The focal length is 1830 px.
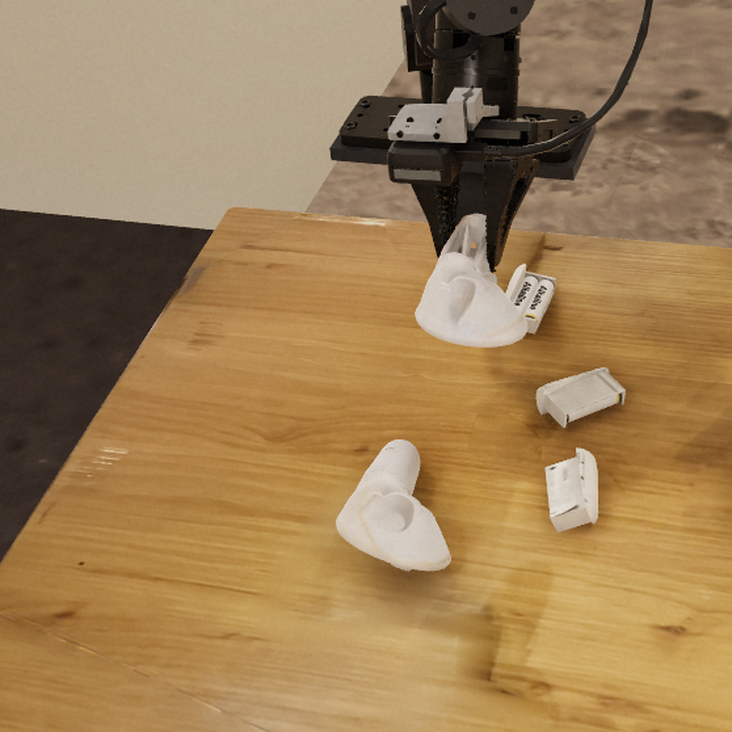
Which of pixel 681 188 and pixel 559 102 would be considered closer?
pixel 681 188

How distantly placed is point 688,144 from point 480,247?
2.352 feet

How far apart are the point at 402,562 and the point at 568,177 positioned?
49.5 cm

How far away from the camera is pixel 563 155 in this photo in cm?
146.9

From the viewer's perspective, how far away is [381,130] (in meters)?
1.527

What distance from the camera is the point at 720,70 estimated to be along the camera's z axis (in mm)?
1997

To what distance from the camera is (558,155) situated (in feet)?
4.819

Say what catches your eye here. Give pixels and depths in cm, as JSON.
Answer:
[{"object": "white battery pack", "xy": [563, 408], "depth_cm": 120.9}, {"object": "white controller", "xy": [471, 319], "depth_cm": 116.0}]

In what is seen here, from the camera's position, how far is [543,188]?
1.835m

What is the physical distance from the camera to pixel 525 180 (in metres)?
1.227

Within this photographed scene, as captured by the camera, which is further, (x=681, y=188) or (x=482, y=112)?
(x=681, y=188)

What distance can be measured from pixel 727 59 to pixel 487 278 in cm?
91.6

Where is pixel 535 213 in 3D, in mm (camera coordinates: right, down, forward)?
(168, -151, 1797)

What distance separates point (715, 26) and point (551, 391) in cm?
98.8

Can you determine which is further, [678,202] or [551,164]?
[678,202]

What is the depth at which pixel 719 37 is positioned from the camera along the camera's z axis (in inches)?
81.03

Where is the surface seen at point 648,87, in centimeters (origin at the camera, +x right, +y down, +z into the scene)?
(30.8, -30.4, 198.3)

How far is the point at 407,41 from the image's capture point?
4.700 ft
